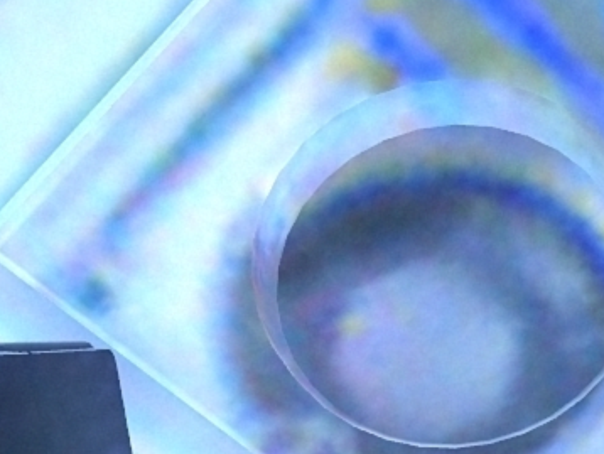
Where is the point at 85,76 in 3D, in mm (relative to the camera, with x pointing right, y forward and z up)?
(-16, 106, 11)

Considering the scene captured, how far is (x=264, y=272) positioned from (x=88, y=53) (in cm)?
2.0

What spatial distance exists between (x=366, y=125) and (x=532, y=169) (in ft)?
0.039

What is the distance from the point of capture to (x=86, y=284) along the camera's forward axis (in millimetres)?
108

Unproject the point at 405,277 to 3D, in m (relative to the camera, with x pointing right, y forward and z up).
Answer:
(0.007, 0.103, -0.004)

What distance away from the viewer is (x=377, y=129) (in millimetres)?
99

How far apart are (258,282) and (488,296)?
1.7 cm

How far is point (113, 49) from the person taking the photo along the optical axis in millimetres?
105

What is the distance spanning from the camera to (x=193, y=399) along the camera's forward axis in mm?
112

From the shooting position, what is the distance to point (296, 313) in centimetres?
10.4

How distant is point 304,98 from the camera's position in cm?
10.2

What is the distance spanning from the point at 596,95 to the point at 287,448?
0.122ft

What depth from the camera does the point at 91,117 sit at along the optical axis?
0.104m

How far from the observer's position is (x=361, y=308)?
104 millimetres

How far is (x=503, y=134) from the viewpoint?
98 millimetres

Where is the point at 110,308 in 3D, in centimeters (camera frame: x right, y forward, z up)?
(-1.4, 10.9, -0.6)
